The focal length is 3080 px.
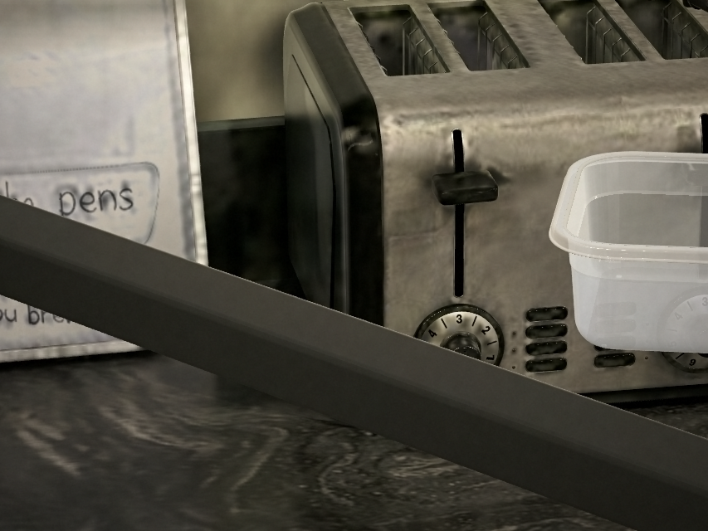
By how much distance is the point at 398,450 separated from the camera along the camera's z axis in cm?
171.2

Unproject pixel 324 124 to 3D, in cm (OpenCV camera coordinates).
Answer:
(-1.7, -8.0, 173.6)

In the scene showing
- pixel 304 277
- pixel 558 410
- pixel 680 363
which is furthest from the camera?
pixel 304 277

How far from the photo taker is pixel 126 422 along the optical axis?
68.87 inches

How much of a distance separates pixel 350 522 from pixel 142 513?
0.367 feet

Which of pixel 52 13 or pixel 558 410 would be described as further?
pixel 52 13

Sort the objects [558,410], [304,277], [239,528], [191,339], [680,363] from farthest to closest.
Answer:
1. [304,277]
2. [680,363]
3. [239,528]
4. [191,339]
5. [558,410]

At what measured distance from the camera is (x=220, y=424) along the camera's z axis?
68.75 inches

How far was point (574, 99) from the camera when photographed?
1699mm

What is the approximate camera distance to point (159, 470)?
1.692m

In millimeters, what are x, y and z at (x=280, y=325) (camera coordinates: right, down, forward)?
(-18, 14, 739)

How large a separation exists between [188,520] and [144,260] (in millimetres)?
872

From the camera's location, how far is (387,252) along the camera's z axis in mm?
1694

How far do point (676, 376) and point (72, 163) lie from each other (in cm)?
37.8

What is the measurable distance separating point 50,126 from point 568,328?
0.335 meters

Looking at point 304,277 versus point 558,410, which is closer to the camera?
point 558,410

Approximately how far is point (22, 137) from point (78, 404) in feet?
0.543

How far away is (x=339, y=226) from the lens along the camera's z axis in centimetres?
171.8

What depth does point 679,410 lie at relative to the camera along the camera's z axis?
1.759m

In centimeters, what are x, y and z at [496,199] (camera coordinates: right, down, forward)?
(7.9, -3.6, 169.2)

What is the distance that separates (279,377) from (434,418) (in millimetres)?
47

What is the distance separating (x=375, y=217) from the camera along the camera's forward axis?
1.685 meters

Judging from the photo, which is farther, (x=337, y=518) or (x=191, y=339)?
(x=337, y=518)
